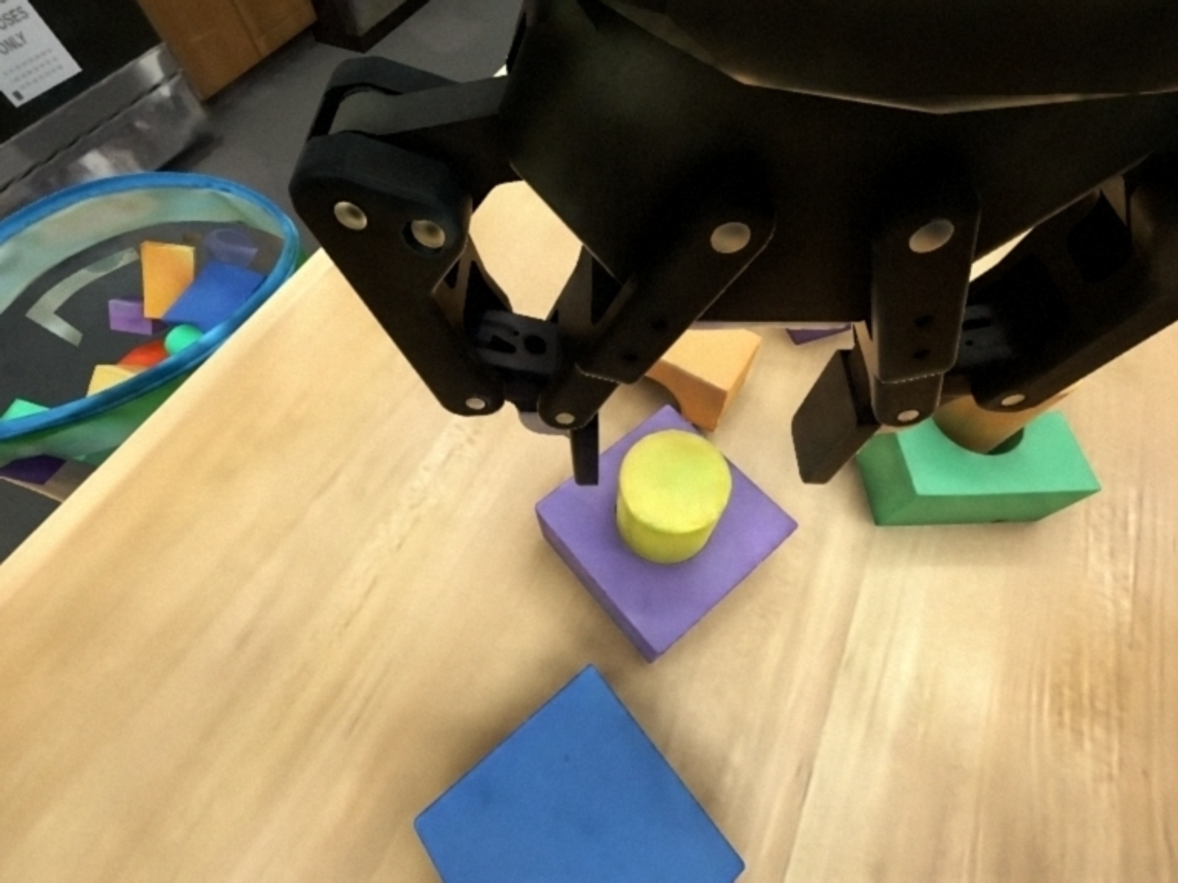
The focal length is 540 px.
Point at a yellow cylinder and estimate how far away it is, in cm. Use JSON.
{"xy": [671, 517], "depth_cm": 17.7}
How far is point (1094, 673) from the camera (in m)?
0.221
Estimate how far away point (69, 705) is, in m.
0.224
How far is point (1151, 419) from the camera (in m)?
0.275
